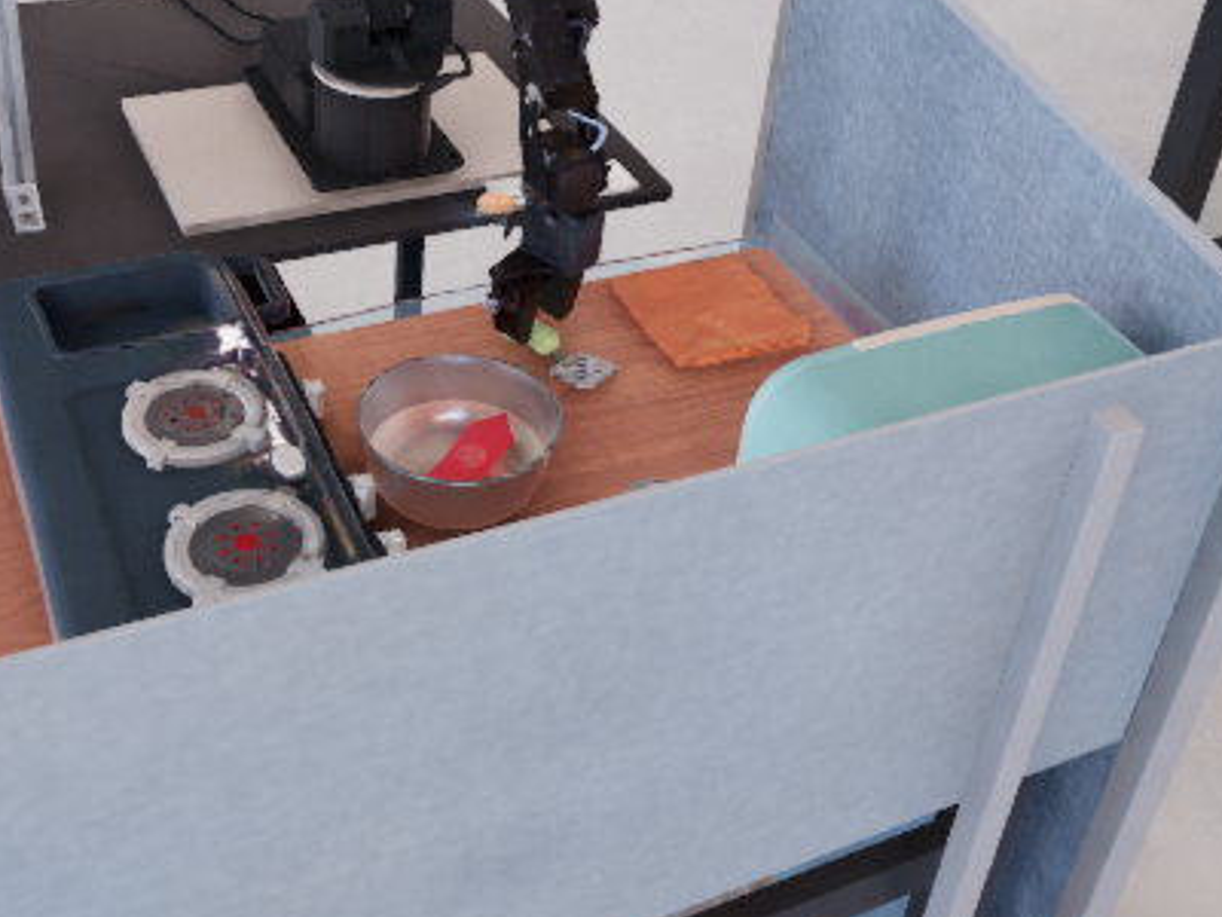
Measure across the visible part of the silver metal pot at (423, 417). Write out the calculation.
Physical size ≈ 11.5 cm
Edge pixels: (364, 441), (559, 441)
Apparent size = 559 - 364 = 195 px
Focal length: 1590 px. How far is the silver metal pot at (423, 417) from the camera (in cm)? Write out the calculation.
Depth = focal length * physical size / apparent size = 1590 * 11.5 / 195 = 93.8 cm
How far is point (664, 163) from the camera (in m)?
2.756
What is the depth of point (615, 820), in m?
0.747
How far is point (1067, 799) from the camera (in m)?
0.999
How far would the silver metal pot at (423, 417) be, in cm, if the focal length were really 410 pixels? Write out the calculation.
Depth = focal length * physical size / apparent size = 410 * 11.5 / 195 = 24.2 cm
